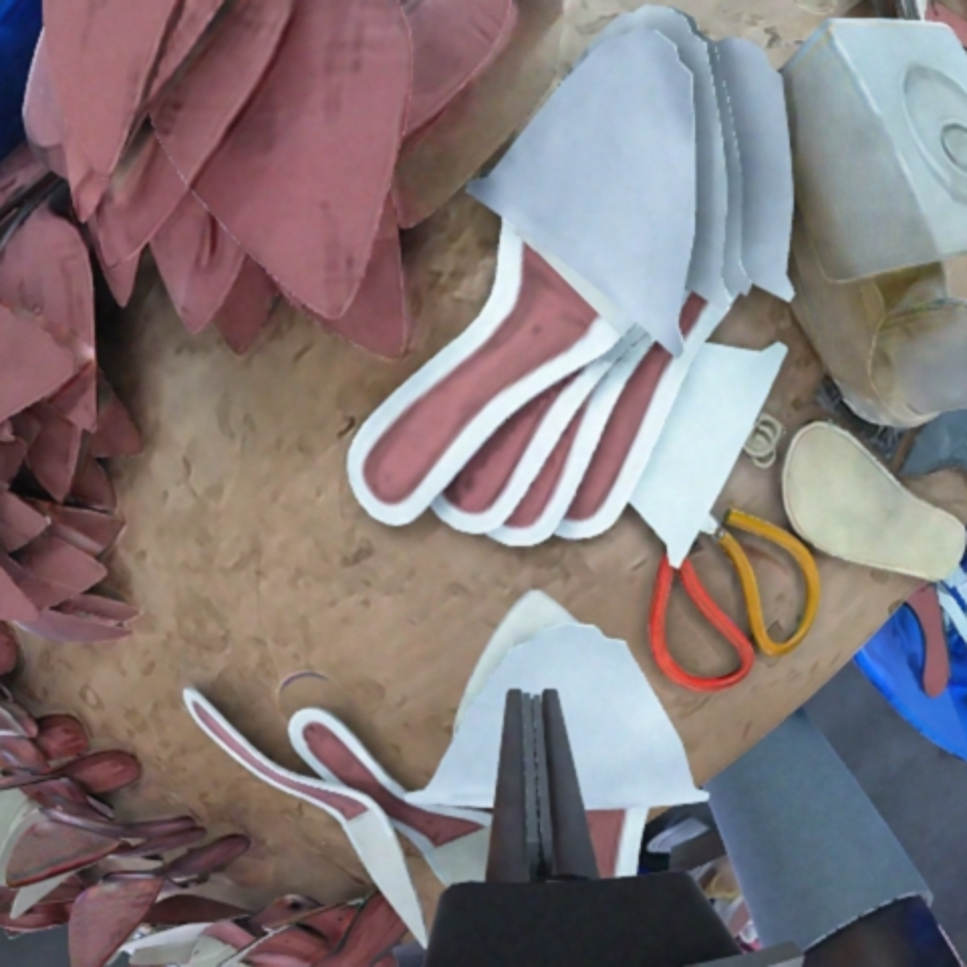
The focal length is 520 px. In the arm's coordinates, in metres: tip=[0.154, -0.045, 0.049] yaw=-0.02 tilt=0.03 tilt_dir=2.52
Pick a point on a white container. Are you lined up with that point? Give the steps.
White container: at (893, 131)
Spot straight below the gripper: (530, 668)
Offset right in the image ≈ 0.139 m
Offset up in the image ≈ 0.194 m
Image right, in the arm's axes = (cos(yaw), sin(yaw)) = (cos(-0.02), sin(-0.02)) = (1.000, -0.020)
Image up, in the arm's axes = (-sin(yaw), cos(yaw)) = (0.020, 1.000)
Move = offset right × image right + offset up × image up = 0.139 × (1.000, -0.020) + 0.194 × (0.020, 1.000) = (0.143, 0.191) m
Goal = tip + move = (0.154, -0.045) + (0.143, 0.191) = (0.297, 0.146) m
Length of the move = √(0.143² + 0.191²) = 0.239 m
Lined up (within 0.02 m)? 0.239 ≥ 0.02, so no
